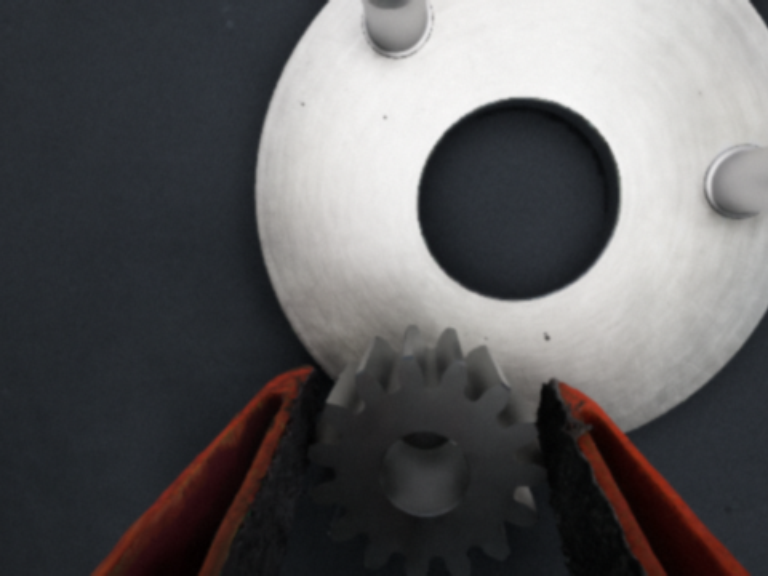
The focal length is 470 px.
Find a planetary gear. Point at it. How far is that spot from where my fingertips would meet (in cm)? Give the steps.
Where the fingertips would meet: pixel (425, 413), depth: about 9.8 cm
Planetary gear: pixel (461, 500), depth: about 8.2 cm
Forward = object depth - fingertip depth = 8.2 - 9.8 = -1.6 cm
Right of the fingertips: about 0.5 cm
Down from the fingertips: about 1.1 cm
Distance = sqrt(forward^2 + right^2 + down^2) = sqrt((-1.6)^2 + 0.5^2 + 1.1^2) = 2.0 cm
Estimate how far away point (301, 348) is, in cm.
13.9
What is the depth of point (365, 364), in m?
0.084
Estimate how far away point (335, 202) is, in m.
0.124
